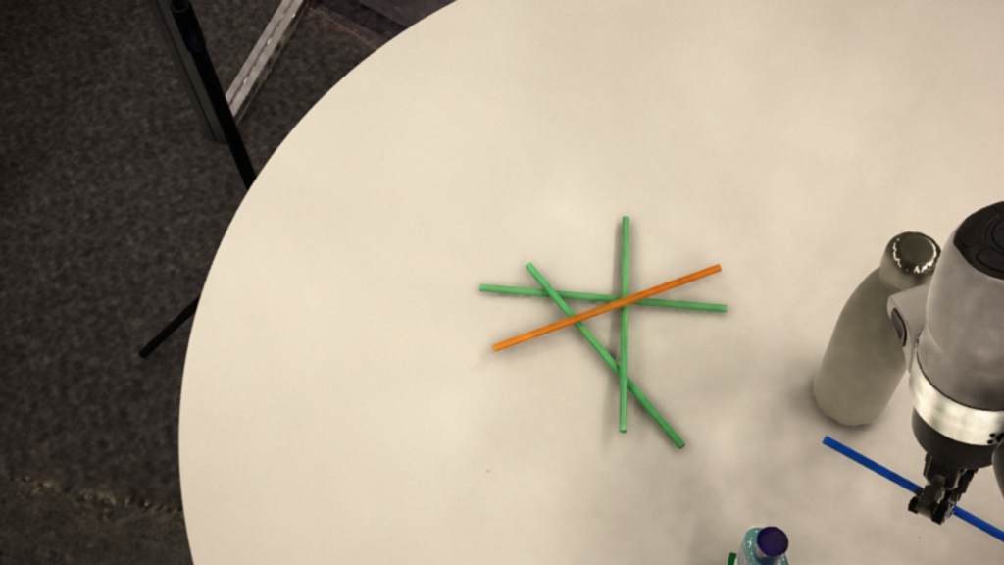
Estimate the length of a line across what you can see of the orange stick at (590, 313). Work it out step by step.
Actual size ~ 24.5 cm
Endpoints: (493, 348), (720, 267)
Size in pixels = sqrt((720 - 493)**2 + (348 - 267)**2) = 241 px
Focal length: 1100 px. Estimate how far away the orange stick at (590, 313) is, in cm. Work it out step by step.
Distance from the camera = focal length * actual size / size in pixels = 1100 * 24.5 / 241 = 111.8 cm
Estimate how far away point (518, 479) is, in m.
1.038
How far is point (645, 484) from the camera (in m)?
1.028
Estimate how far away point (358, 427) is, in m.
1.076
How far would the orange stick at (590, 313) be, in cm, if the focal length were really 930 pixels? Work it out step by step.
Distance from the camera = focal length * actual size / size in pixels = 930 * 24.5 / 241 = 94.5 cm
